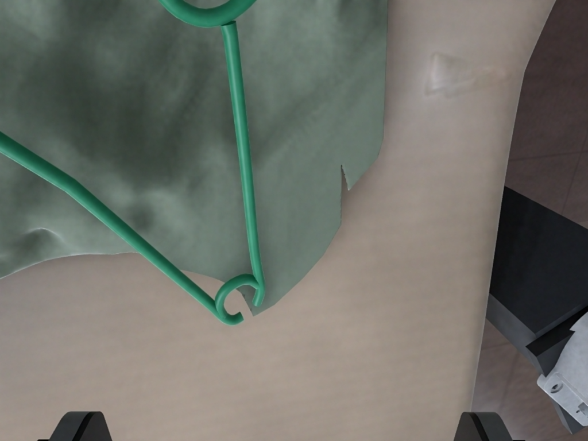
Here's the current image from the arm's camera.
### In its own camera frame, must the tool tip rise or drop to point straight at the green plastic hanger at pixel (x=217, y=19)?
up

### To point the jaws dead-on at pixel (x=64, y=4), how much should they move horizontally and vertically in the end effector's frame?
left by 4.0 inches; up by 3.7 inches

### 2 inches forward along the gripper axis — would that still leave it short of the green plastic hanger? Reply YES or NO.
YES

### Need the vertical delta between the gripper's pointing axis and pixel (x=252, y=438) in end-effector coordinates.
down by 12.7 inches

### left/right distance from the fingertips to the green plastic hanger
left by 1.2 inches

### side-to-side offset of pixel (x=149, y=308) from fingertips
left by 4.7 inches

